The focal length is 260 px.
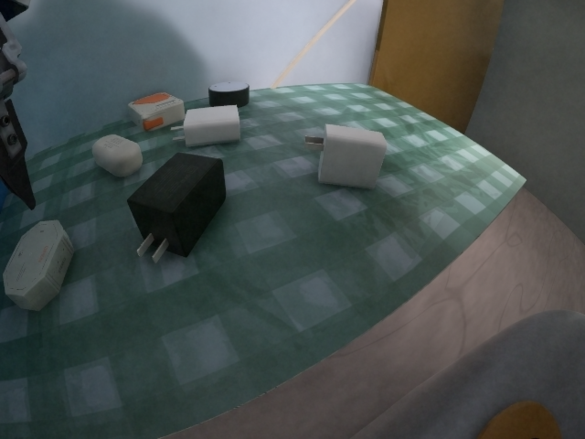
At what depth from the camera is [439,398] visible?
0.475ft

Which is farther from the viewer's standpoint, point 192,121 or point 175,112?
point 175,112

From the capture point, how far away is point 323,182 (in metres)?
0.221

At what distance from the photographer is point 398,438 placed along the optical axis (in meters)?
0.125

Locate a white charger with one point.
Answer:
(204,126)

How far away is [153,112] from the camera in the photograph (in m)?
0.271

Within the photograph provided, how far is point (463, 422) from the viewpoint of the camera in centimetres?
10.1

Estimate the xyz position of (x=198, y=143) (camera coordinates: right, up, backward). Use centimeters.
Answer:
(-9.9, 8.1, -25.4)

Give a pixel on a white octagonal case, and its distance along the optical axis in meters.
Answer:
[47, 263], 0.113 meters

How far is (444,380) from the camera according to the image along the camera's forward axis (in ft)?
0.569

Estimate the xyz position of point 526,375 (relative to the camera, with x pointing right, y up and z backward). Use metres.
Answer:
(0.167, -0.111, -0.105)

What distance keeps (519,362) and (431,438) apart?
0.089 m

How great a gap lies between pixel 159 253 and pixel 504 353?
26.5 cm

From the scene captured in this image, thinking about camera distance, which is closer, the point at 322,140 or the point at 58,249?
the point at 58,249

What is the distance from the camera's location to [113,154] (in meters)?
0.196

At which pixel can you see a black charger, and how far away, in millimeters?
[185,182], 147 millimeters

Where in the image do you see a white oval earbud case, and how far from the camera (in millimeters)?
[111, 155], 196 millimeters

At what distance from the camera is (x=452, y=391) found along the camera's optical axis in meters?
0.140

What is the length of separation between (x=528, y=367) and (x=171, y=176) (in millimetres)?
289
